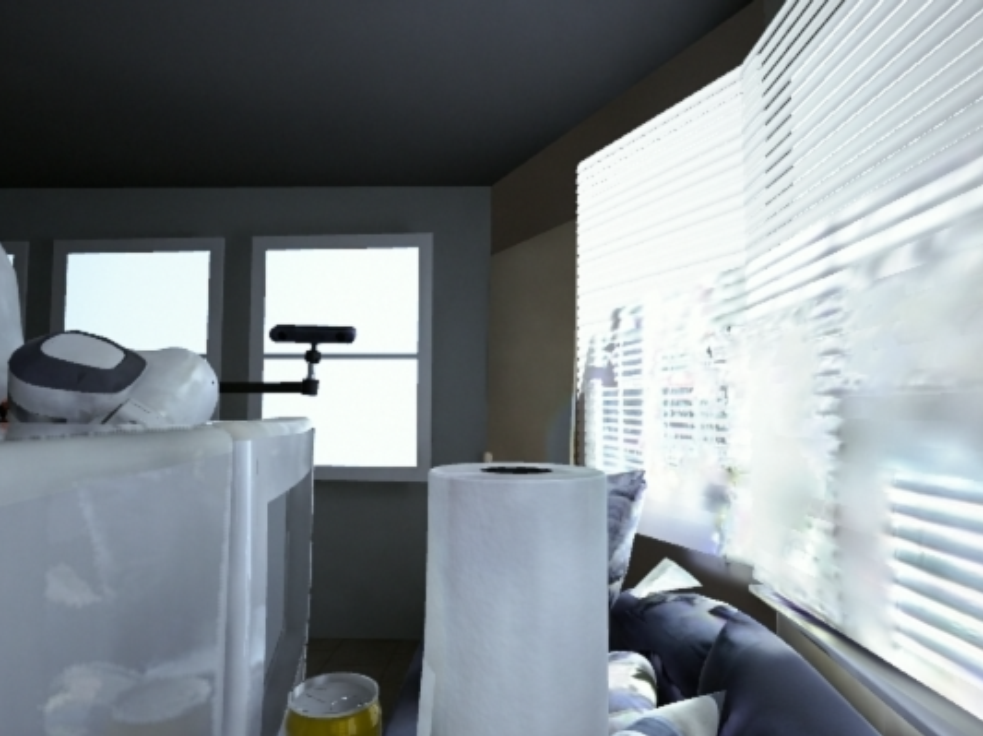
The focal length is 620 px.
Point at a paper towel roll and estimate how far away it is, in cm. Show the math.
Pixel: (537, 578)
Edge pixels: (426, 600), (608, 600)
Size in pixels = 608 − 426 = 182 px
Actual size ≈ 9.4 cm
Distance from the camera = focal length × actual size ÷ size in pixels = 620 × 9.4 ÷ 182 = 32.0 cm
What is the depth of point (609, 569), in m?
1.53
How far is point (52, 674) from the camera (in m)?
0.17
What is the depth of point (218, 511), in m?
0.30
